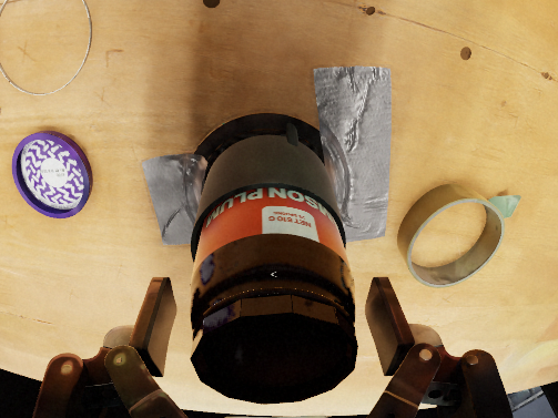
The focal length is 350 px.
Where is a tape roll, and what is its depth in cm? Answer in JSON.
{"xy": [446, 273], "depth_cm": 25.5}
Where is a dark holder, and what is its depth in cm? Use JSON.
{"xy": [255, 143], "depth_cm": 18.9}
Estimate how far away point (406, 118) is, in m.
0.20
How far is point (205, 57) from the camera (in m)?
0.18
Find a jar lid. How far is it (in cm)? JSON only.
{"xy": [61, 191], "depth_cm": 22.5}
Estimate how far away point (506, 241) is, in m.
0.26
